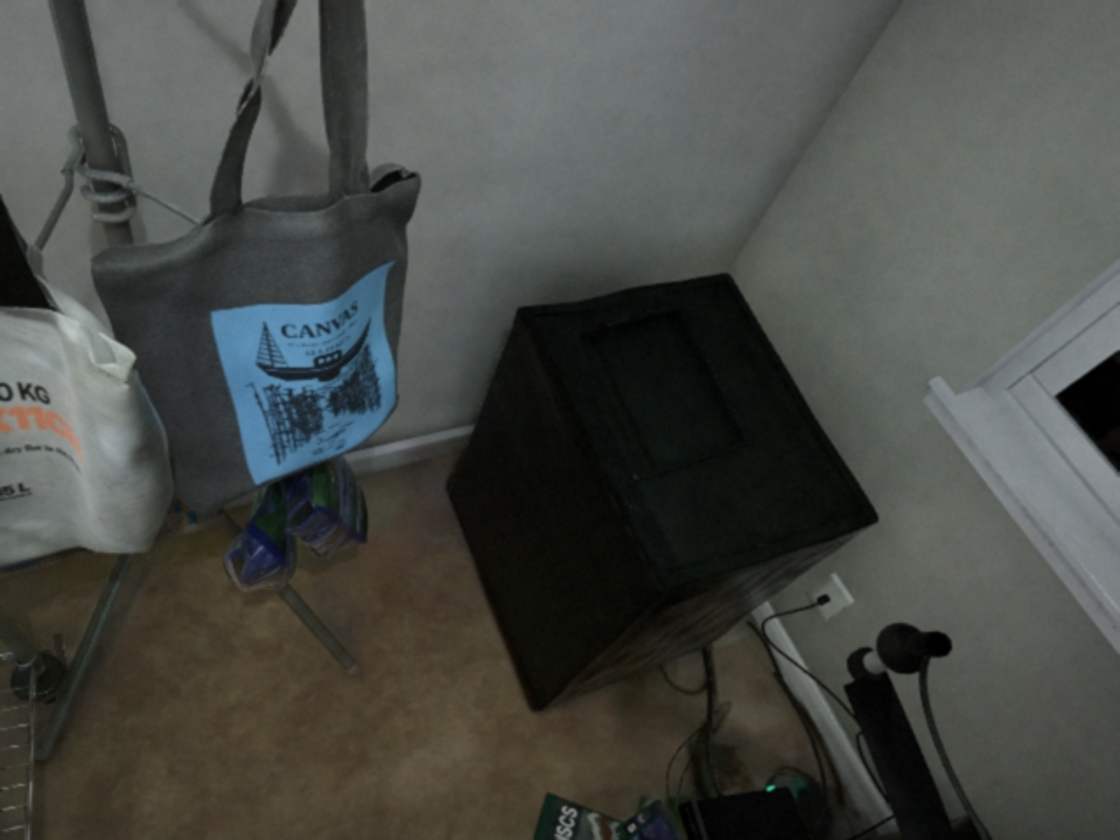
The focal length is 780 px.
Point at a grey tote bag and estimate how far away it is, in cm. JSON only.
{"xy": [298, 307], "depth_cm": 71.7}
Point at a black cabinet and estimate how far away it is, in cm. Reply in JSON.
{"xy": [699, 496], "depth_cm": 131.5}
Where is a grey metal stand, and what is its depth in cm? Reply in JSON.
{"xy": [114, 186], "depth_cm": 85.1}
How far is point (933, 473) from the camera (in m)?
1.478
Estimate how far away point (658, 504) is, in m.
1.281
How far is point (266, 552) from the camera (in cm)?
97.7
